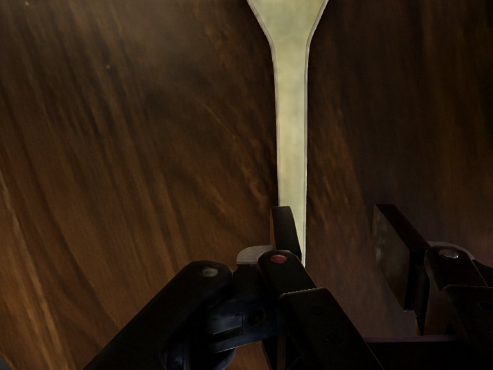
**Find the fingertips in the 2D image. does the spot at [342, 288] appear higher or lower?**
Lower.

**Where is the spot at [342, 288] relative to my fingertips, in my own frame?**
Right 1.1 centimeters; down 3.6 centimeters; forward 1.6 centimeters.

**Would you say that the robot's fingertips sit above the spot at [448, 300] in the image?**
Yes.

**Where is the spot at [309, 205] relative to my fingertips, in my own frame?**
Left 0.4 centimeters; up 0.1 centimeters; forward 2.2 centimeters.

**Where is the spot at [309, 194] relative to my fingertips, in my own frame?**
Left 0.5 centimeters; up 0.5 centimeters; forward 2.3 centimeters.

